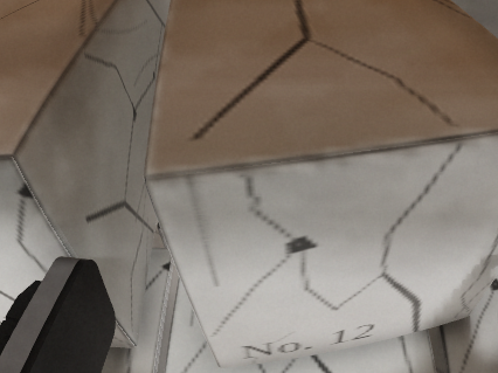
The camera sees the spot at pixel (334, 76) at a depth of 0.074 meters.
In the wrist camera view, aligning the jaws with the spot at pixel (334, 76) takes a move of 0.003 meters right and 0.039 meters up.
